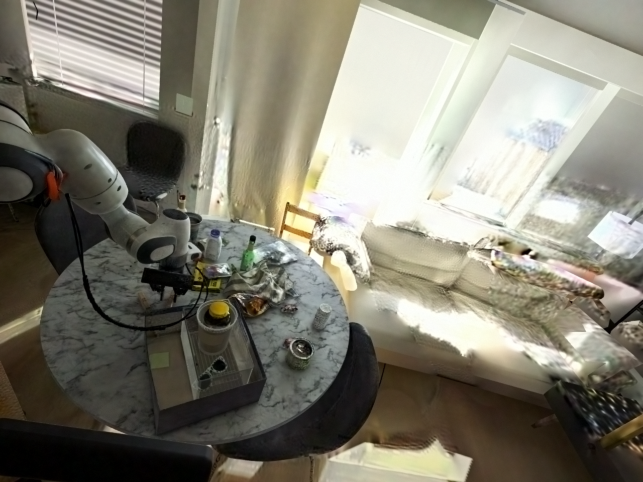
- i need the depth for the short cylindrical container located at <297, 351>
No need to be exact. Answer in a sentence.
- The z-distance from the camera to the short cylindrical container located at <297, 351> is 109 cm.
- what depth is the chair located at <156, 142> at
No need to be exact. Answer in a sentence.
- The estimated depth of the chair located at <156, 142> from the camera is 230 cm.
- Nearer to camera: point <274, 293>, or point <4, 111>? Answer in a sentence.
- Of point <274, 293> and point <4, 111>, the shallower in depth is point <4, 111>.
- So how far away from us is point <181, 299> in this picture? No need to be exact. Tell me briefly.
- The depth at point <181, 299> is 115 cm.
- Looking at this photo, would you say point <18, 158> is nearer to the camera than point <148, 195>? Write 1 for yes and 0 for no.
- 1
